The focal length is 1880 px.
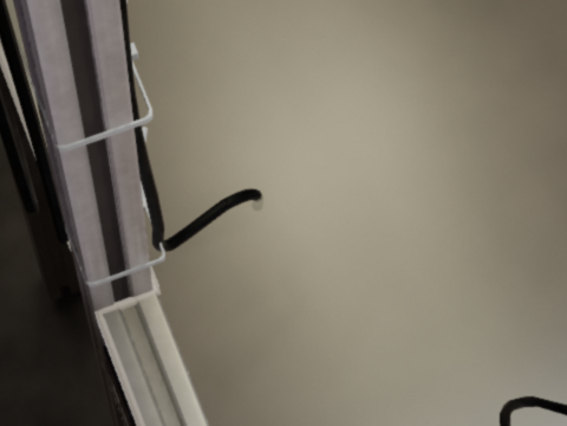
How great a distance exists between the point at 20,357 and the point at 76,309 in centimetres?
6.5

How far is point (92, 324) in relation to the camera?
3.150 feet

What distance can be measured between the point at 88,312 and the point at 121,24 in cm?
34.8

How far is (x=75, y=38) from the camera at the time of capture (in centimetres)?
62.9

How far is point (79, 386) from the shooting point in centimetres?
165.0

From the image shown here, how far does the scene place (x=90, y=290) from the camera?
0.849 metres

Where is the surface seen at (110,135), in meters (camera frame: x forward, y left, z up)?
(0.692, 0.064, 0.028)

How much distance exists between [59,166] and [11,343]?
96.7 centimetres

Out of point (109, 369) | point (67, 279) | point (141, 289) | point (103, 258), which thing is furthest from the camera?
point (67, 279)

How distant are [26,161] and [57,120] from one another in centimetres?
73.2

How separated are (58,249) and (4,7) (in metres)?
0.915

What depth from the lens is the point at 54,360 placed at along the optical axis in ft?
5.437

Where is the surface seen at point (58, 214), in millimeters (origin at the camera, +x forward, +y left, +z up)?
(840, 100, -1)

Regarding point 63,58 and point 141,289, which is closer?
point 63,58

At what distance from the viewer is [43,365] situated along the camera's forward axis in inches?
65.18

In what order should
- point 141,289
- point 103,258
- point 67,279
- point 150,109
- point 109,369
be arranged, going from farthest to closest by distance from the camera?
1. point 67,279
2. point 109,369
3. point 141,289
4. point 103,258
5. point 150,109

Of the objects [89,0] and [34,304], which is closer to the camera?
[89,0]

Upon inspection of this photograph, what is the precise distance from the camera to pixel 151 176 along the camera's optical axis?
2.541 ft

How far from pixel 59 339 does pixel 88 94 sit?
101.0 centimetres

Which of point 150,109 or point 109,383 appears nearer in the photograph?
point 150,109

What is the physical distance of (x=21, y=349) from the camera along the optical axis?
1.660m

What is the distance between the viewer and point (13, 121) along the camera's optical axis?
4.246 feet

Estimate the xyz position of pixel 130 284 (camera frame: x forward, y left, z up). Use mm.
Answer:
(864, 70, -33)
